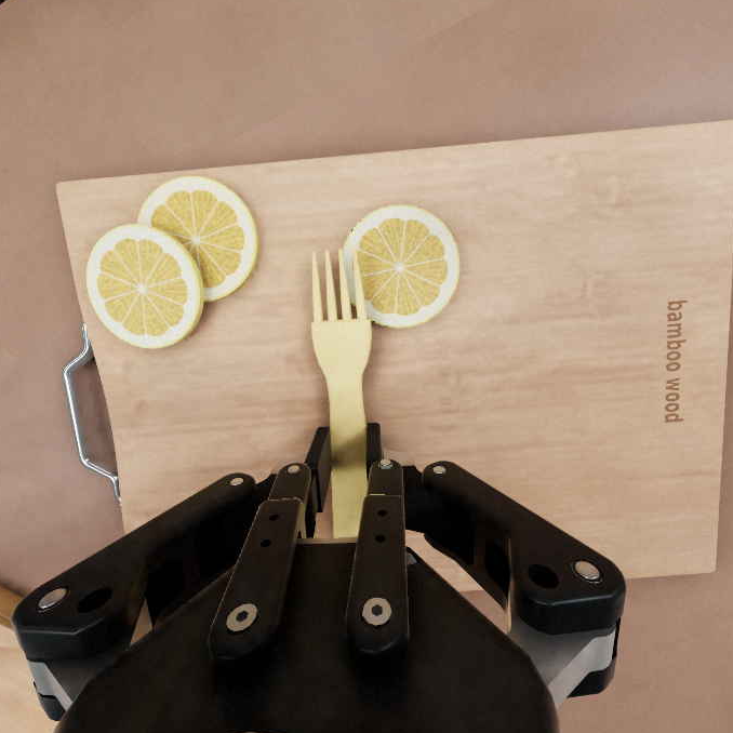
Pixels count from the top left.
the spot at pixel (x=289, y=53) / the yellow fork at pixel (x=343, y=382) distance	168 millimeters
the yellow fork at pixel (x=343, y=382) z-depth	152 millimeters
the spot at pixel (x=719, y=581) distance from lens	201 millimeters
